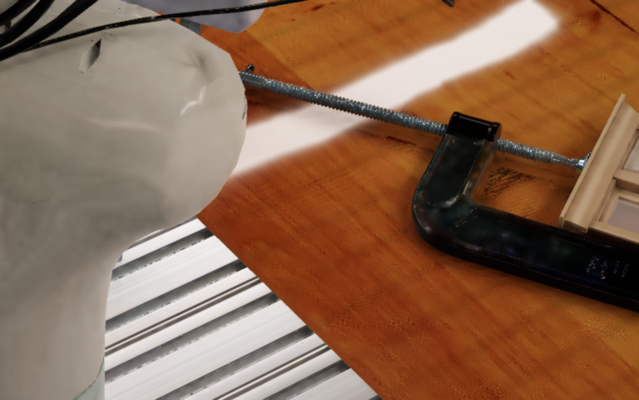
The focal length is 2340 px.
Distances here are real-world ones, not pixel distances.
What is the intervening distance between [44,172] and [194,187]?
0.243 feet

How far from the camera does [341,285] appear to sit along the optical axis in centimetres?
163.2

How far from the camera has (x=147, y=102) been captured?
3.724 feet

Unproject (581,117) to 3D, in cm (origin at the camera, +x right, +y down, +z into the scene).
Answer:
(20.1, -6.3, 180.3)

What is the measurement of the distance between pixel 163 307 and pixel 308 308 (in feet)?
0.33

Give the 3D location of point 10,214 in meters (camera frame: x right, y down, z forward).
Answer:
(-0.157, 0.007, 1.188)

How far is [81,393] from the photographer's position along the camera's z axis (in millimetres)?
1305

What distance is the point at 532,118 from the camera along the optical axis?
179.7 cm

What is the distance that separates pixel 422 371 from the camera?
157.2 centimetres

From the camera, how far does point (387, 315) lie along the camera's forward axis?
1612 millimetres

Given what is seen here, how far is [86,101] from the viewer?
3.727 ft

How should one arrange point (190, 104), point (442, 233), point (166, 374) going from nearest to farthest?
1. point (190, 104)
2. point (166, 374)
3. point (442, 233)

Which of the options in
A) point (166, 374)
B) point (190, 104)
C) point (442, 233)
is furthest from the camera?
point (442, 233)

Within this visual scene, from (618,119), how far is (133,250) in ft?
1.27

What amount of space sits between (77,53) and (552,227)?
604mm

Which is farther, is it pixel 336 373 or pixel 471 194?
pixel 471 194

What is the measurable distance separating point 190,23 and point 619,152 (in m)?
0.39

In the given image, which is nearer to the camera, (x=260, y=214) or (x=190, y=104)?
(x=190, y=104)

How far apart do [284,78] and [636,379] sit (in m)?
0.39

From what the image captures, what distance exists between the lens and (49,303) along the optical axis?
123.3 centimetres

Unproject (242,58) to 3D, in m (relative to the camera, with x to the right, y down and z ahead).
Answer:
(-0.060, -0.110, 1.825)

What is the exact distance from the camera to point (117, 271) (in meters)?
1.63
